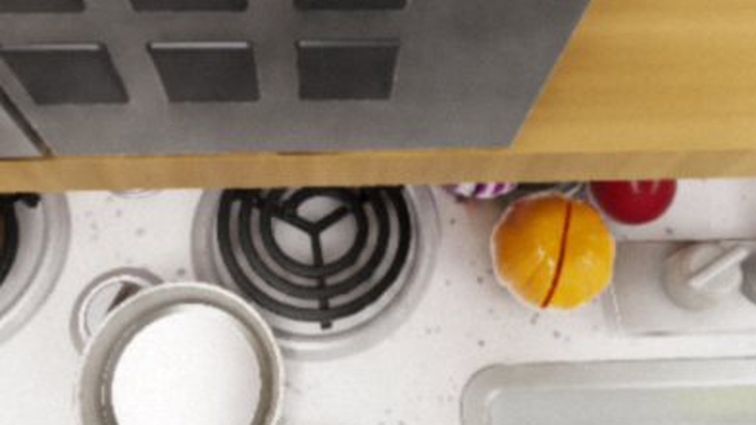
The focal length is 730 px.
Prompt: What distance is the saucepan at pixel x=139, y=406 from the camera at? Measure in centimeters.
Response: Approximately 36.8 centimeters.

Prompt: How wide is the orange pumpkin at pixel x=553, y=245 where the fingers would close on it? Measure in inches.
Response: It's about 2.4 inches across.

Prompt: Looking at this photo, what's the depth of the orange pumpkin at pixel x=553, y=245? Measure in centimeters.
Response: The camera is 36.7 centimeters from the orange pumpkin at pixel x=553, y=245.

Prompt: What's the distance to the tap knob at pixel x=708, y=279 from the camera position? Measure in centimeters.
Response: I'd say 35.9 centimeters.

